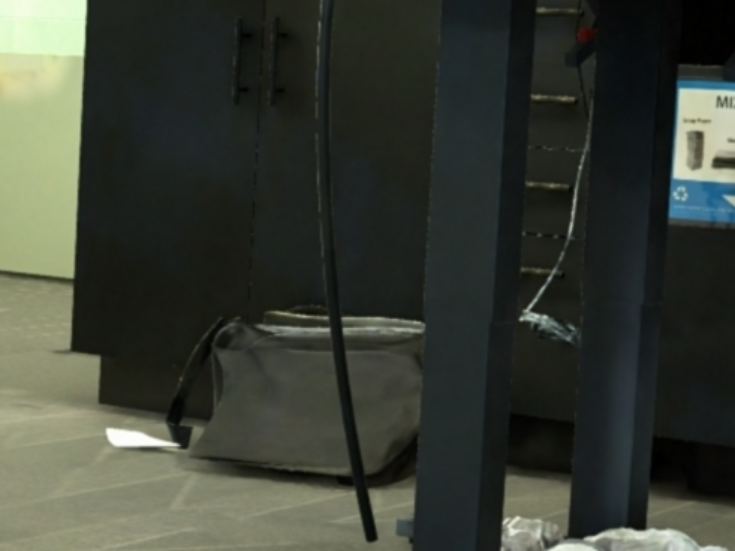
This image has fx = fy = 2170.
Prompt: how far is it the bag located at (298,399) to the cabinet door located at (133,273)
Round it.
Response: 0.6 m.

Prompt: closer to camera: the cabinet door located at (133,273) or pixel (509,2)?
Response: Pixel (509,2).

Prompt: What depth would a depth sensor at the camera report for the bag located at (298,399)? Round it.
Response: 3.5 m.

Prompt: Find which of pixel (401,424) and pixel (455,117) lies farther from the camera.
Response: Pixel (401,424).

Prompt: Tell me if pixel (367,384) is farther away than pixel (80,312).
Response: No.

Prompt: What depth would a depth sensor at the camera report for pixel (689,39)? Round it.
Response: 3.6 m.

